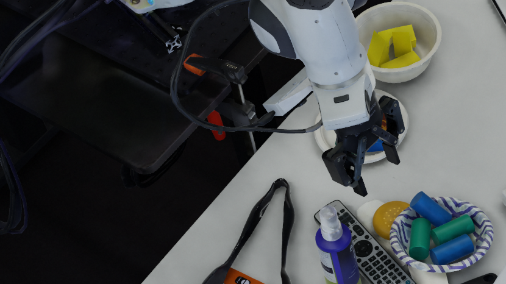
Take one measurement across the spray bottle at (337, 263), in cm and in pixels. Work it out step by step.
Physical span ~ 5.0 cm
Edges: (321, 267), (356, 259)
Span in pixels = sqrt((356 - 321)**2 + (267 - 259)**2) = 36 px
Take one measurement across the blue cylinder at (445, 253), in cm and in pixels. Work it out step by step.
Physical span ~ 6.4 cm
Edges: (431, 260), (471, 241)
Span in pixels = sqrt((471 - 431)**2 + (260 - 241)**2) = 44 px
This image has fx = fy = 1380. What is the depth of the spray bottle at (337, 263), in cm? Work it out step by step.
Depth = focal length * physical span / span in pixels = 1380 * 5.0 / 36 = 191.7 cm
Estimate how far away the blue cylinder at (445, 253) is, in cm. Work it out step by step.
Depth = focal length * physical span / span in pixels = 1380 * 6.4 / 44 = 200.7 cm
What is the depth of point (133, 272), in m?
3.038
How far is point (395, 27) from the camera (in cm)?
226.8
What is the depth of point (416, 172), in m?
2.144
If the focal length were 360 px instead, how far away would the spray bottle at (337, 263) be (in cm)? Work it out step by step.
Depth = focal length * physical span / span in pixels = 360 * 5.0 / 36 = 50.0 cm
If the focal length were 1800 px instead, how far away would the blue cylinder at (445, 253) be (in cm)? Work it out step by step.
Depth = focal length * physical span / span in pixels = 1800 * 6.4 / 44 = 261.8 cm
